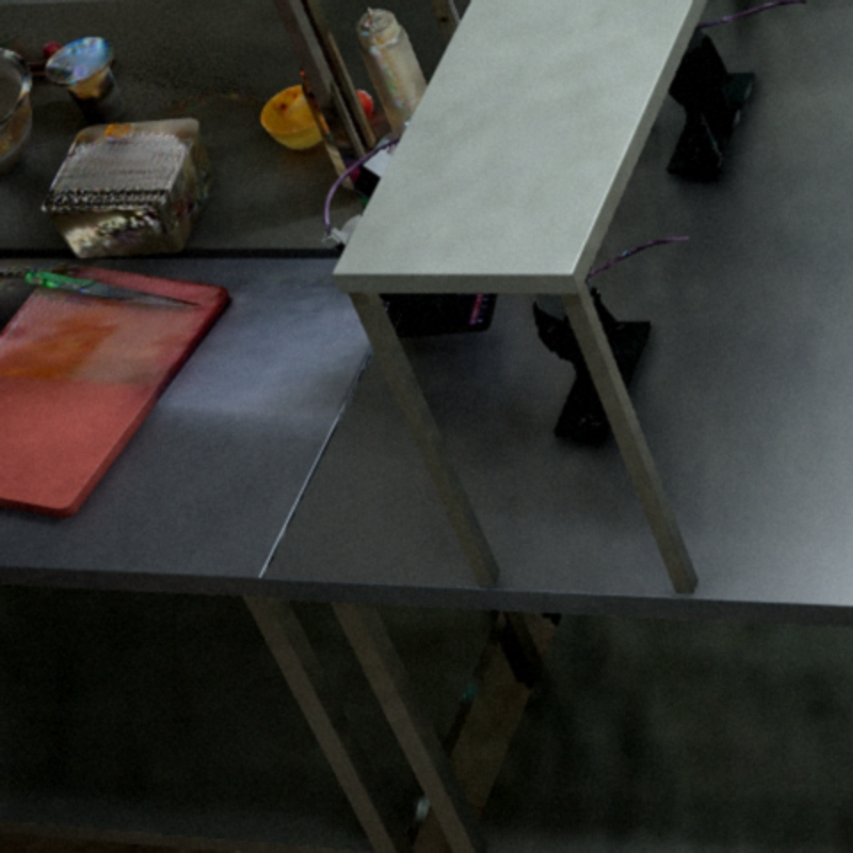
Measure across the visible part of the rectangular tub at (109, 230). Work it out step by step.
Real size ~ 24.0 cm
Edge pixels: (75, 255), (214, 176)
Size in the image = sqrt((214 - 75)**2 + (255 - 176)**2) = 160 px
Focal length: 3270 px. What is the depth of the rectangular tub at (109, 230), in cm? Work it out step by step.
Distance = focal length * real size / size in the image = 3270 * 24.0 / 160 = 490.5 cm
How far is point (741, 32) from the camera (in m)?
4.842
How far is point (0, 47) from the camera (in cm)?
536.6
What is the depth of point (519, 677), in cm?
519.7
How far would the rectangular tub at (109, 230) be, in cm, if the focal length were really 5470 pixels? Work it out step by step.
Distance = focal length * real size / size in the image = 5470 * 24.0 / 160 = 820.5 cm
